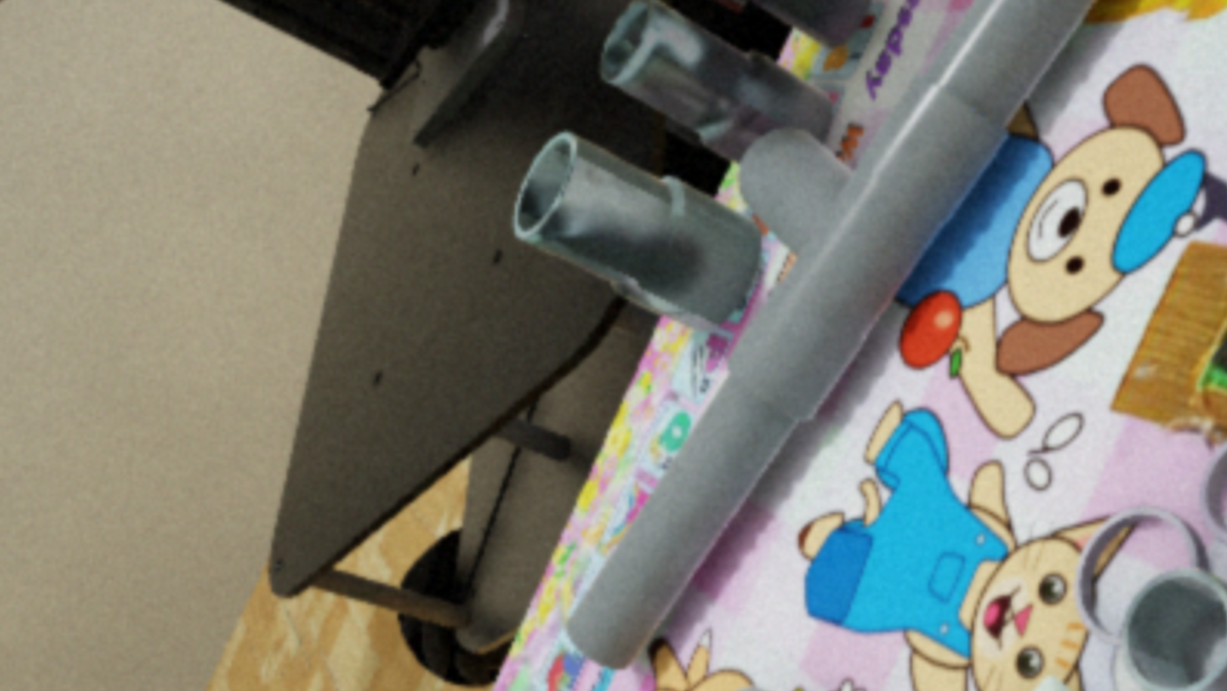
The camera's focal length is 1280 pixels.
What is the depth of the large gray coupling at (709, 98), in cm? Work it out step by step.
True size ≈ 3.7 cm
Edges: (692, 128), (739, 49)
Apparent size = √((739 - 692)² + (128 - 49)²) = 92 px
Depth = focal length × true size / apparent size = 1280 × 3.7 / 92 = 51.5 cm
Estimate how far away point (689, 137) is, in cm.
105.4
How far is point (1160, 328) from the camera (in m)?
0.354
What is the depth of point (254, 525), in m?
2.200
